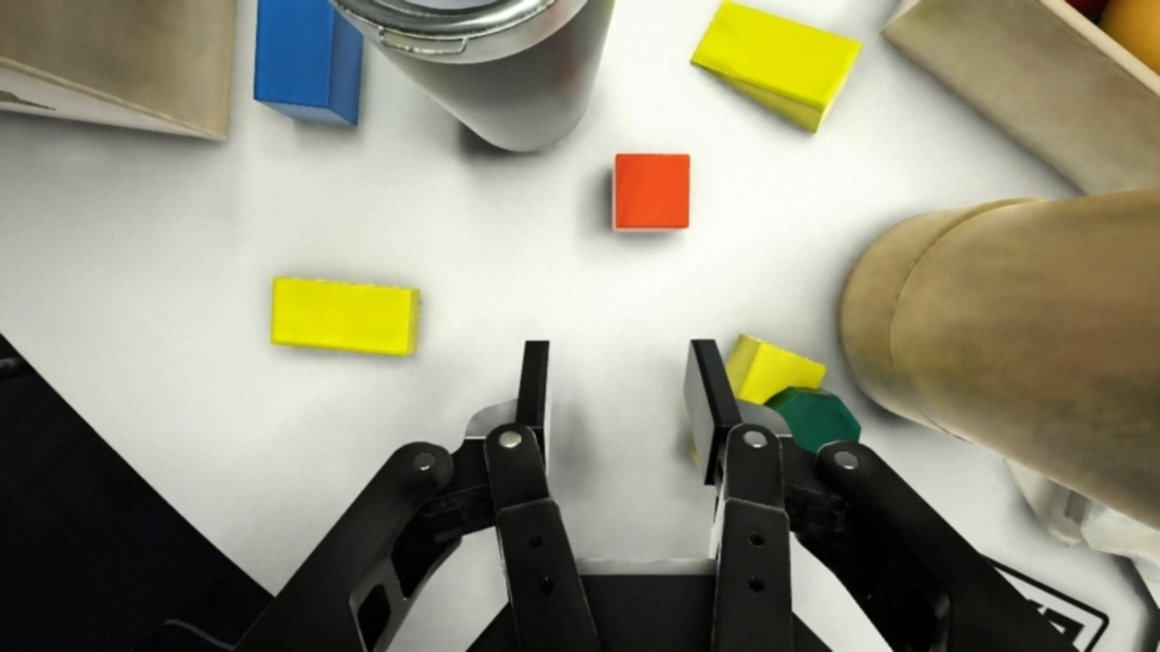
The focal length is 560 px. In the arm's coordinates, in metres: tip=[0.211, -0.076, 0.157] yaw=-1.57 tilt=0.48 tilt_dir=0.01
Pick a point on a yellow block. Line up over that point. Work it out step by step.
Yellow block: at (296, 324)
Spot straight below the gripper: (607, 329)
Gap right in the image ≈ -0.135 m
Gap up in the image ≈ 0.004 m
Image right, in the arm's axes = (cos(yaw), sin(yaw)) = (cos(-1.57), sin(-1.57)) = (0.001, -1.000)
Image up, in the arm's axes = (-sin(yaw), cos(yaw)) = (1.000, 0.001)
Move = gap right × image right + gap up × image up = -0.135 × (0.001, -1.000) + 0.004 × (1.000, 0.001) = (0.004, 0.135) m
Goal = tip + move = (0.211, -0.076) + (0.004, 0.135) = (0.215, 0.059) m
Distance to move = √(0.004² + 0.135²) = 0.135 m
Lined up before moving (within 0.02 m)? 0.135 ≥ 0.02, so no
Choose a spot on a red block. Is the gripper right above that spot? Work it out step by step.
Red block: at (658, 197)
Spot straight below the gripper: (607, 329)
Gap right in the image ≈ 0.019 m
Gap up in the image ≈ 0.056 m
Image right, in the arm's axes = (cos(yaw), sin(yaw)) = (cos(-1.57), sin(-1.57)) = (0.001, -1.000)
Image up, in the arm's axes = (-sin(yaw), cos(yaw)) = (1.000, 0.001)
Move = gap right × image right + gap up × image up = 0.019 × (0.001, -1.000) + 0.056 × (1.000, 0.001) = (0.056, -0.019) m
Goal = tip + move = (0.211, -0.076) + (0.056, -0.019) = (0.267, -0.095) m
Distance to move = √(0.056² + (-0.019)²) = 0.059 m
Lined up (within 0.02 m)? 0.059 ≥ 0.02, so no
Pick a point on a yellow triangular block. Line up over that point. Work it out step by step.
Yellow triangular block: at (764, 52)
Spot straight below the gripper: (607, 329)
Gap right in the image ≈ 0.064 m
Gap up in the image ≈ 0.116 m
Image right, in the arm's axes = (cos(yaw), sin(yaw)) = (cos(-1.57), sin(-1.57)) = (0.001, -1.000)
Image up, in the arm's axes = (-sin(yaw), cos(yaw)) = (1.000, 0.001)
Move = gap right × image right + gap up × image up = 0.064 × (0.001, -1.000) + 0.116 × (1.000, 0.001) = (0.116, -0.064) m
Goal = tip + move = (0.211, -0.076) + (0.116, -0.064) = (0.327, -0.140) m
Distance to move = √(0.116² + (-0.064)²) = 0.132 m
Lined up before moving (within 0.02 m)? 0.132 ≥ 0.02, so no
